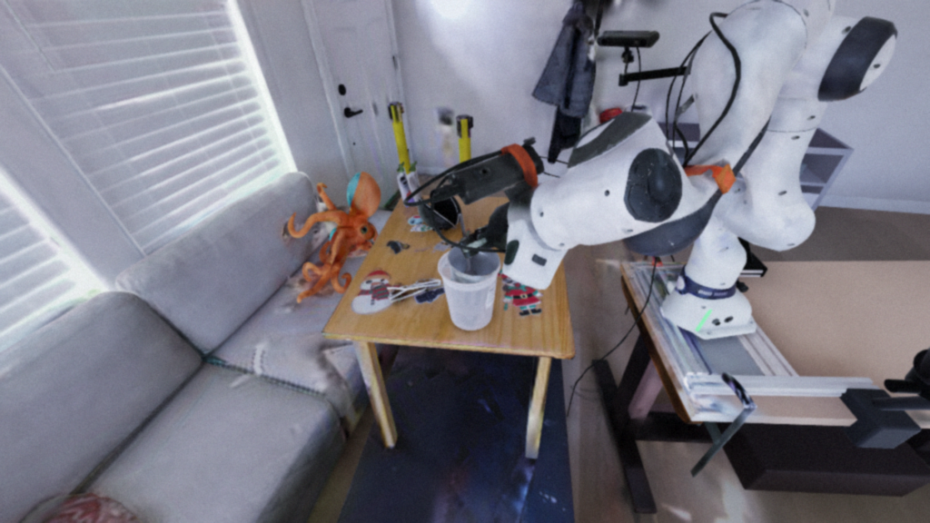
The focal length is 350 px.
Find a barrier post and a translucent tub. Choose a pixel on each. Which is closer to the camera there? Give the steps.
Barrier post: at (465, 151), depth ≈ 183.3 cm
Translucent tub: at (462, 306), depth ≈ 65.2 cm
Comparison: 65.2 < 183.3
Answer: translucent tub
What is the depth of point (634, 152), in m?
0.318
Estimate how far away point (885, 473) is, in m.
1.073
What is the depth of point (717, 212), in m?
0.778
